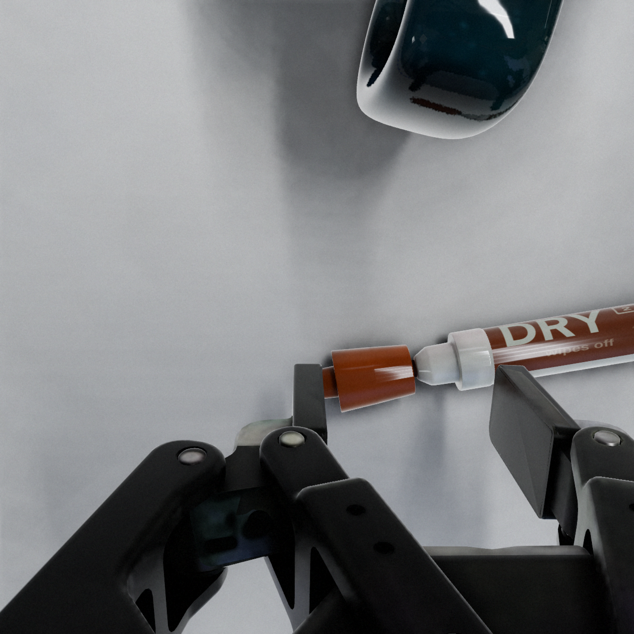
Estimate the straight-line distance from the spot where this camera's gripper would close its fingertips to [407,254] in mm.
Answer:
47

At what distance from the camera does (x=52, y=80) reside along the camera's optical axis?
0.582ft

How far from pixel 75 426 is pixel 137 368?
3.0 cm

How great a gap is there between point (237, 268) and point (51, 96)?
70mm

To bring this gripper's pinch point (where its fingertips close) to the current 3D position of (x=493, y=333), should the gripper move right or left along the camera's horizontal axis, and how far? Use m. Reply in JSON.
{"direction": "right", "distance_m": 0.029}

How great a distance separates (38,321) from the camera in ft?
0.652

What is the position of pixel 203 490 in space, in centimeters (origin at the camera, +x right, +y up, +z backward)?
(-1.9, -2.9, -10.9)

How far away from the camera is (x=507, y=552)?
0.097 metres

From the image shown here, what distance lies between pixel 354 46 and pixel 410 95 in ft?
0.238

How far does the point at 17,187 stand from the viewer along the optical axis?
0.186m

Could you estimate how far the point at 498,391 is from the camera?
0.542 ft

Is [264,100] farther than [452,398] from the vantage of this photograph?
No

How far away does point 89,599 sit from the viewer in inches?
3.20

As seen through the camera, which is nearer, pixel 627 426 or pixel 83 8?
pixel 83 8

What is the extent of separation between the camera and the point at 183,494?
0.105m

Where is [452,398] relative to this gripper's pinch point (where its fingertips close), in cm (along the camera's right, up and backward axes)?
(2.1, -0.6, -4.0)

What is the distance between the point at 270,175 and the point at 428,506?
125 mm

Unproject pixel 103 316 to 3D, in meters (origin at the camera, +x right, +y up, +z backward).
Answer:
(-0.066, 0.000, -0.199)

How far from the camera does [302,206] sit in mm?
190

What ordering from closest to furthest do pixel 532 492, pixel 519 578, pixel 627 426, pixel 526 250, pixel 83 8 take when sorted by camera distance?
1. pixel 519 578
2. pixel 532 492
3. pixel 83 8
4. pixel 526 250
5. pixel 627 426

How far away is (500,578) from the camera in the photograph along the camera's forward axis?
90 millimetres

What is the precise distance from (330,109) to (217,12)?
0.129ft

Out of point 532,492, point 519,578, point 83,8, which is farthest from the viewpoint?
point 83,8

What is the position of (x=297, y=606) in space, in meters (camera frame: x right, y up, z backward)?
(-0.003, -0.048, -0.106)

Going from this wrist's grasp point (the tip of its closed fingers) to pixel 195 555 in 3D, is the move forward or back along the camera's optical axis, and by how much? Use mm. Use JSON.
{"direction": "back", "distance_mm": 57}

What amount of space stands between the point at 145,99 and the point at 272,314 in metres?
0.072

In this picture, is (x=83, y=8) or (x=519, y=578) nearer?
(x=519, y=578)
